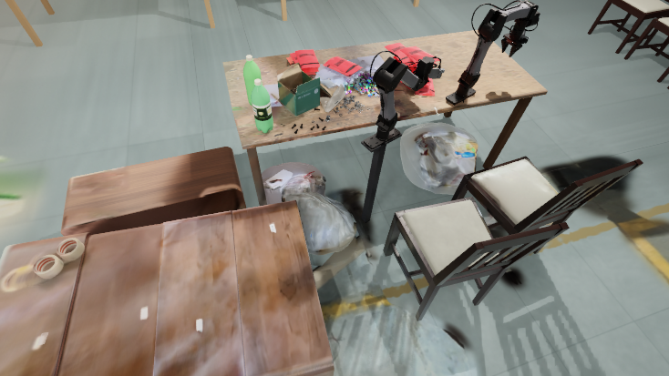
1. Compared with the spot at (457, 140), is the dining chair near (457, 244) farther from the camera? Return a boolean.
False
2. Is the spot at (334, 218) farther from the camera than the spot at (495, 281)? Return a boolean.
True
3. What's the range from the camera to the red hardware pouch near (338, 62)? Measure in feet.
7.0
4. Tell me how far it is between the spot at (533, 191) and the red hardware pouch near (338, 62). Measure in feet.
4.5
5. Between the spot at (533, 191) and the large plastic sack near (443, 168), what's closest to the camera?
spot at (533, 191)
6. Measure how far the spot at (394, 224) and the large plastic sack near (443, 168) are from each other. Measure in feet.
2.4
